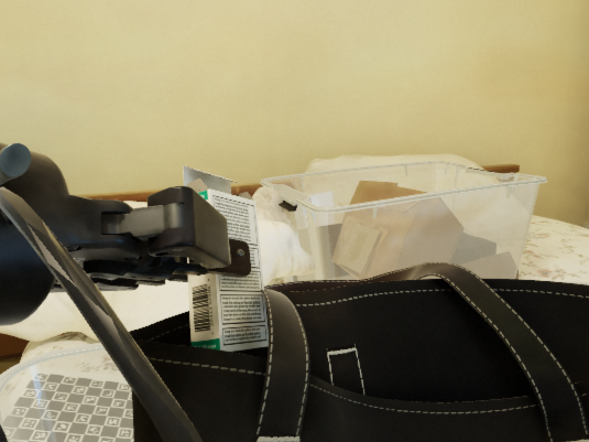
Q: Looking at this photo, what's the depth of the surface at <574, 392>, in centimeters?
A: 32 cm
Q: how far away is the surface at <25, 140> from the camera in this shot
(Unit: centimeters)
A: 176 cm
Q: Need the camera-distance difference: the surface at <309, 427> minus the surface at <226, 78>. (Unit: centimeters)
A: -149 cm
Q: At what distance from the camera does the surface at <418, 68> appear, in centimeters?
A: 178 cm
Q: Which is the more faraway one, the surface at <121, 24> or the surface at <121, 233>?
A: the surface at <121, 24>
